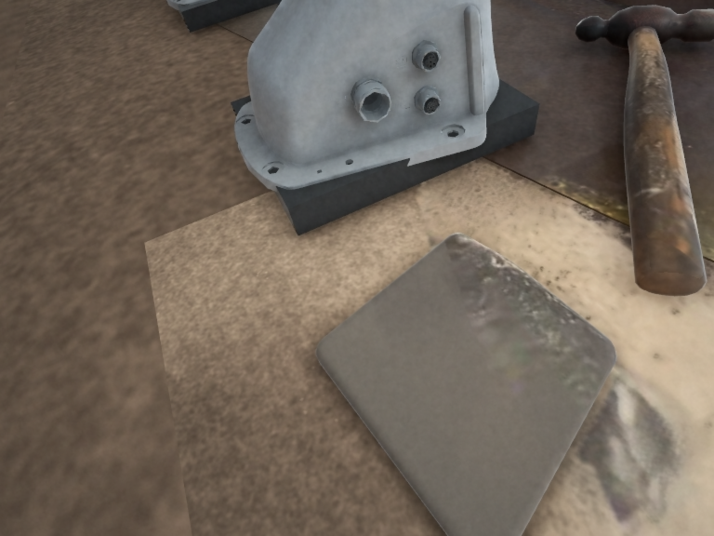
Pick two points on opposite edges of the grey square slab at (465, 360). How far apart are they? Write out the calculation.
Real size ≈ 12.3 cm
Edges: (398, 277), (555, 471)
Size in pixels = √((555 - 398)² + (471 - 277)²) = 250 px
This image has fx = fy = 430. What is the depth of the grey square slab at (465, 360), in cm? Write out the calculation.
Depth = focal length × real size / size in pixels = 430 × 12.3 / 250 = 21.2 cm
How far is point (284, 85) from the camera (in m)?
0.278
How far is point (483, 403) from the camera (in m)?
0.203
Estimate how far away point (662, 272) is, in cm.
22.5
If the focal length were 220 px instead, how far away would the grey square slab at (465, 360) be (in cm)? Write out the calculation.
Depth = focal length × real size / size in pixels = 220 × 12.3 / 250 = 10.8 cm
